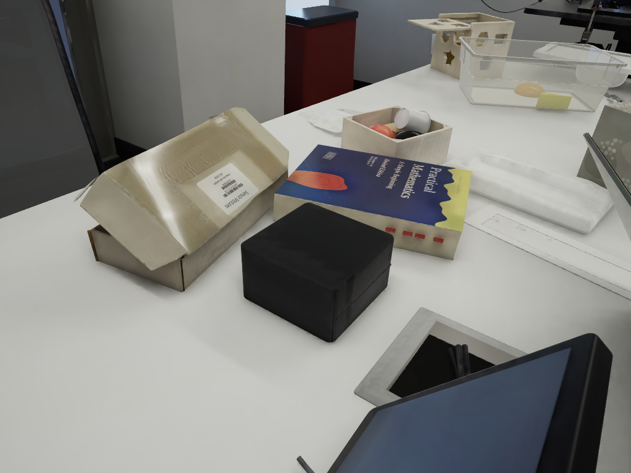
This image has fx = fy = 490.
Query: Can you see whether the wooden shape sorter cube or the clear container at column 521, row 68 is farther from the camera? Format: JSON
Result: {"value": "wooden shape sorter cube"}
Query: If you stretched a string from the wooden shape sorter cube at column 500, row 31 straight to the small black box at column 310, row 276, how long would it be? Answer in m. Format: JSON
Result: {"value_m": 1.103}
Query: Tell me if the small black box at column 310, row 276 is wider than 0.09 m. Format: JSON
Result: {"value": true}
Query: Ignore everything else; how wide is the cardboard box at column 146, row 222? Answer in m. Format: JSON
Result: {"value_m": 0.147}
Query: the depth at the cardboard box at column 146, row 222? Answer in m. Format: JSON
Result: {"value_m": 0.494}
